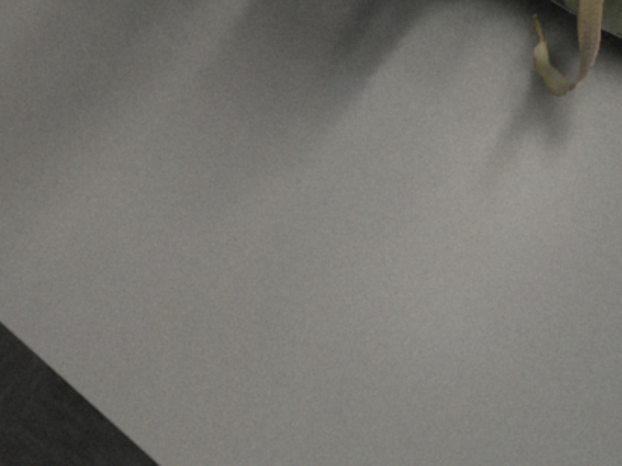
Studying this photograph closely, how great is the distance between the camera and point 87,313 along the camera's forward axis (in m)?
0.253

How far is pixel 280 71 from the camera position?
26.0cm

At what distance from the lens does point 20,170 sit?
283mm

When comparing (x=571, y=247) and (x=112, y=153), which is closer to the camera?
(x=571, y=247)

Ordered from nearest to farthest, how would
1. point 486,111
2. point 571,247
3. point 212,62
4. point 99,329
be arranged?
point 571,247
point 486,111
point 99,329
point 212,62

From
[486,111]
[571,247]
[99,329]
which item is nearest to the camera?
[571,247]

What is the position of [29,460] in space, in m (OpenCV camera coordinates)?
(-0.527, 0.427, 1.087)

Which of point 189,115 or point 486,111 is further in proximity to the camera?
point 189,115

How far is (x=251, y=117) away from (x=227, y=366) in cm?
11.2

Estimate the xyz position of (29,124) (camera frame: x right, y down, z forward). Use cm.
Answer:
(-14.3, -5.5, 28.9)

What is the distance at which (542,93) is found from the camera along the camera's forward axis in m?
0.225

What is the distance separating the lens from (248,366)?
22.9 cm

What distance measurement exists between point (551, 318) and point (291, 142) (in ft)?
0.429

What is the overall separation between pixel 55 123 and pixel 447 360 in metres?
0.221

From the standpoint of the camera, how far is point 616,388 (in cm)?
19.3

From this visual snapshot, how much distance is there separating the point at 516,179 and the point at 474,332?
0.064 m

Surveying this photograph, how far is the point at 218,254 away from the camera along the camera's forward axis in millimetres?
244

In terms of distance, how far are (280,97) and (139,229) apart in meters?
0.088

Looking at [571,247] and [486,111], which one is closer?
[571,247]

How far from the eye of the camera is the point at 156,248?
253 millimetres

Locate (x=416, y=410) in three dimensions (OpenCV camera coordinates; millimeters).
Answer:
(40, 67, 208)

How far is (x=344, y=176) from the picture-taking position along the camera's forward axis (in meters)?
0.239

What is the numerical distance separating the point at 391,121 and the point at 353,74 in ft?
0.099
